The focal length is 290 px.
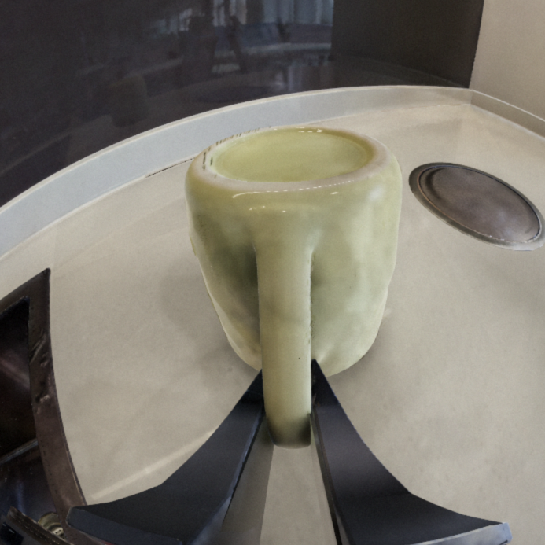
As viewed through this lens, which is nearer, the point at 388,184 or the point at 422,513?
the point at 422,513

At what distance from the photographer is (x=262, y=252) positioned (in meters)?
0.075

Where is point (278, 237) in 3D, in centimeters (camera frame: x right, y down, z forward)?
(0.1, -0.9, 7.3)

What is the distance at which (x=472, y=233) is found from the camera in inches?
8.22

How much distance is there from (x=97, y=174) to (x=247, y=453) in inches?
13.97

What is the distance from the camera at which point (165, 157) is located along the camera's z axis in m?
0.339

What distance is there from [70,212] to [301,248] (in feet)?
1.167

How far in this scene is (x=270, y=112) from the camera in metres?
0.378

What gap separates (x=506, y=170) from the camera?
305 mm

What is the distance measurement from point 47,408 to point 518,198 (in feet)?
1.598

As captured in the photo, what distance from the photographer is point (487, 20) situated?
0.426 metres

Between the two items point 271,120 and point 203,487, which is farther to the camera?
point 271,120

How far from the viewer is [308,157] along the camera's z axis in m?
0.096

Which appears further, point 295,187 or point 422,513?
point 295,187

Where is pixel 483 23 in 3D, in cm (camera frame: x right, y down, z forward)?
(56.6, -72.8, 44.5)

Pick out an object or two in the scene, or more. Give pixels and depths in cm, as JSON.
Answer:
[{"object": "light green mug", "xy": [319, 285], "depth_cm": 8.6}]

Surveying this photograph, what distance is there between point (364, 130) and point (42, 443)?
1.683ft

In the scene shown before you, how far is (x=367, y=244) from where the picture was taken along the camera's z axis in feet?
0.273
